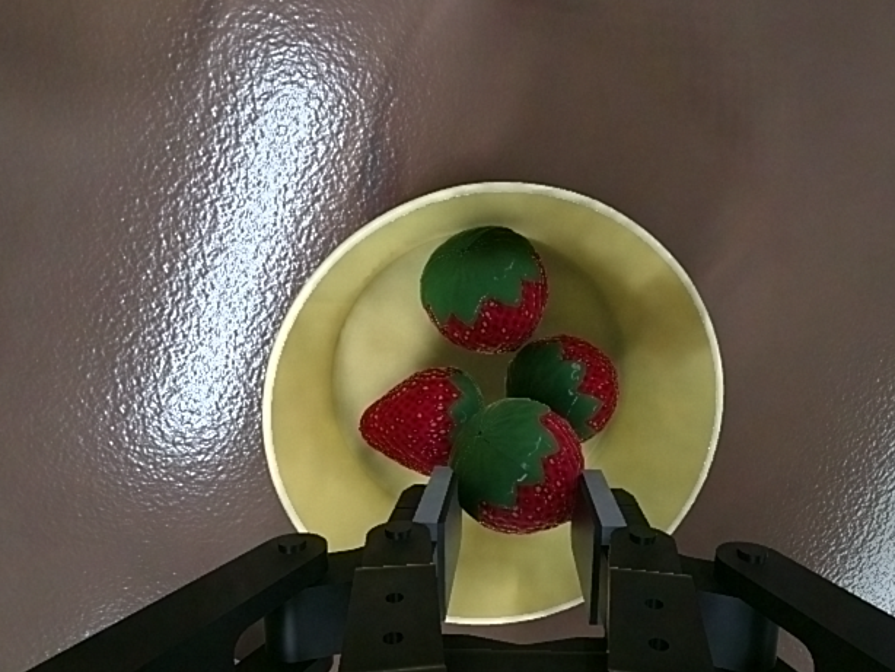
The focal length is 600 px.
[request] I'm curious how wide the red strawberry located at 497,454 is.
[reply] 3.2 cm
[request] camera to the red strawberry located at 497,454 distance pls
[reply] 14.0 cm
